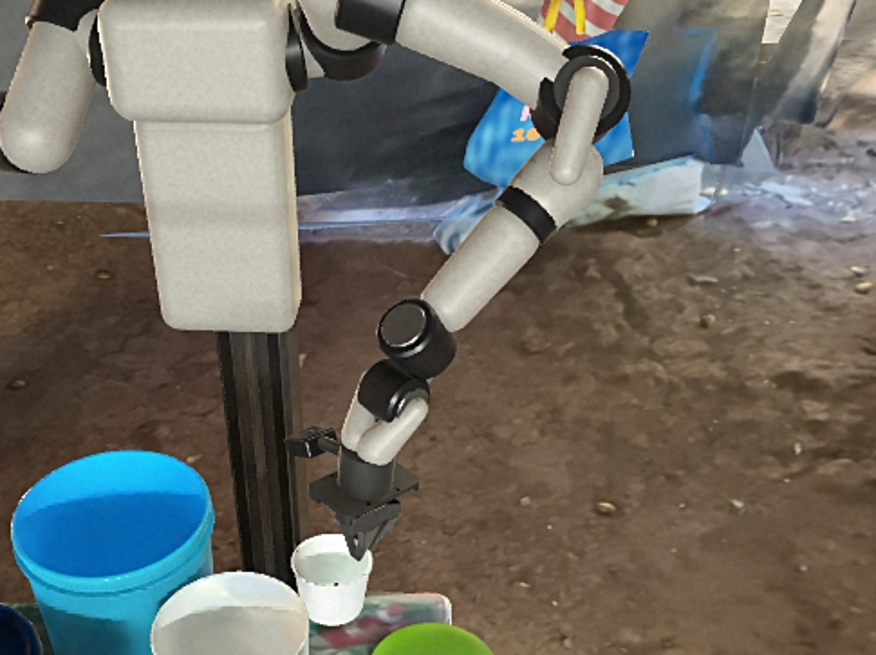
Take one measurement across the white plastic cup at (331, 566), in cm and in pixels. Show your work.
Physical size ~ 9.9 cm
Endpoints: (331, 534), (331, 626)
Size in the image = 626 - 534 = 92 px
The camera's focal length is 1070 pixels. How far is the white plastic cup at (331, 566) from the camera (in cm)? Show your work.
Distance from the camera = focal length * physical size / size in the image = 1070 * 9.9 / 92 = 115.1 cm
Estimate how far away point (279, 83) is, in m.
1.12
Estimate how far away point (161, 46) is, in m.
1.10
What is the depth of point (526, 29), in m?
1.01
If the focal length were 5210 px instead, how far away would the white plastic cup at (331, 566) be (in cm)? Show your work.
Distance from the camera = focal length * physical size / size in the image = 5210 * 9.9 / 92 = 560.6 cm
